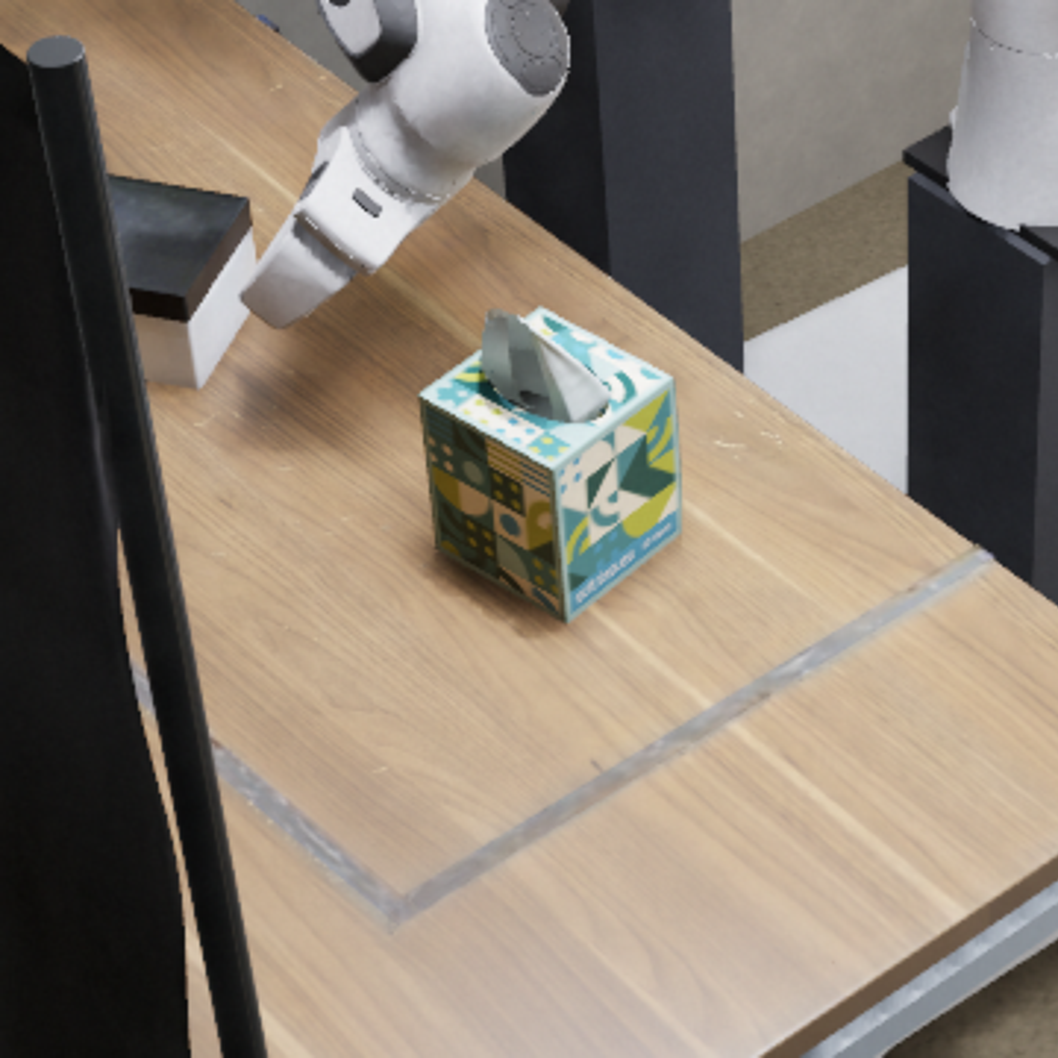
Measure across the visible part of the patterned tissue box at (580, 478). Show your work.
True span ~ 19.2 cm
Opposite edges: (426, 388), (676, 534)
Span in the image = sqrt((676 - 426)**2 + (534 - 388)**2) = 290 px
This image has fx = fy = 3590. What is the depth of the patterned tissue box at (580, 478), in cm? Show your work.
Distance = focal length * true span / span in the image = 3590 * 19.2 / 290 = 237.7 cm
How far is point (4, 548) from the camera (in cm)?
141.1
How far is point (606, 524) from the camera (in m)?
2.227
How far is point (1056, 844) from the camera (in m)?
2.102
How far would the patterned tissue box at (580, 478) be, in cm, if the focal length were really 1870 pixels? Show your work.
Distance = focal length * true span / span in the image = 1870 * 19.2 / 290 = 123.8 cm
